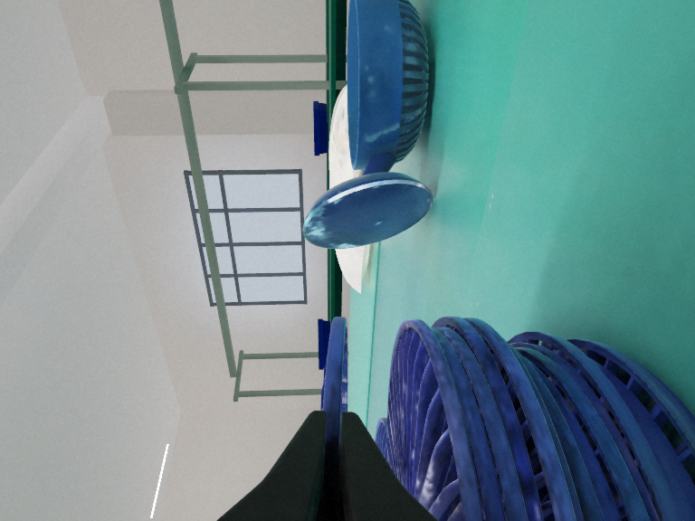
**which of the dark blue spoked disc located at (408, 460) and the blue round fixture located at (371, 209) does the camera see from farther away**
the blue round fixture

**Of the surface at (406, 475) and the surface at (445, 146), which is a longer way from the camera?**
the surface at (445, 146)

**Distance of the dark blue fan grille located at (465, 331) from the lens? [meters]**
approximately 0.158 metres

**Is it the surface at (429, 228) or the surface at (545, 371) that's farther from the camera?**
the surface at (429, 228)

**How far from the camera would you say the surface at (580, 212) is? [meters]**
approximately 0.185 metres

**How distant is the surface at (429, 228) from the surface at (545, 371)? [meters]**
approximately 0.288 metres

**How far away does the surface at (598, 296) sit from the point where this was shot? [meters]**
approximately 0.174 metres

**Work out how far the surface at (425, 505) is from the camera's viewpoint. [meters]**
approximately 0.154 metres

